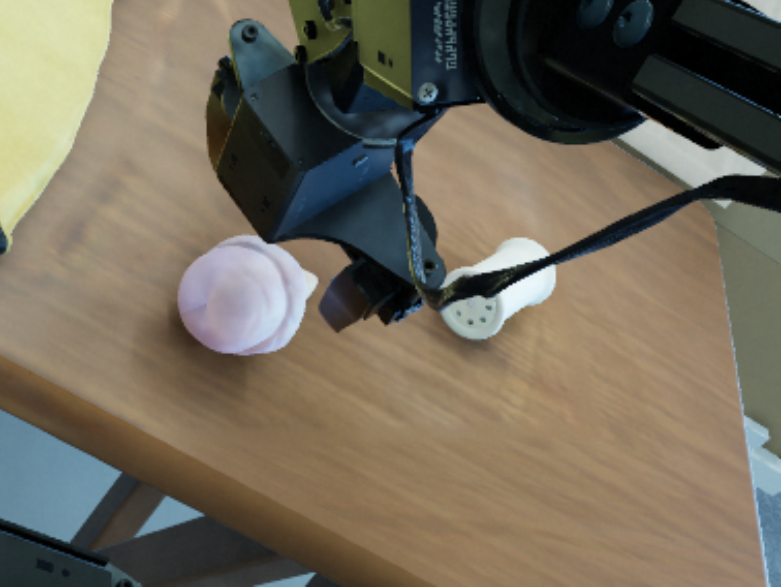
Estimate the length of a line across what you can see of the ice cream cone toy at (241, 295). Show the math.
Actual span ≈ 4.5 cm
Edges: (188, 269), (299, 324)
Apparent span = √((299 − 188)² + (324 − 269)²) = 124 px
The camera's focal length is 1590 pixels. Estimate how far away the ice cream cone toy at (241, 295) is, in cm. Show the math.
Distance from the camera = focal length × actual span ÷ apparent span = 1590 × 4.5 ÷ 124 = 57.7 cm
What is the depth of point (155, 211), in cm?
58.8
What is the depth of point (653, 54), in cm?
26.7
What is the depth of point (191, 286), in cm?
53.4
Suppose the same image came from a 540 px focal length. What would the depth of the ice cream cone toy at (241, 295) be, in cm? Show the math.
Distance from the camera = focal length × actual span ÷ apparent span = 540 × 4.5 ÷ 124 = 19.6 cm
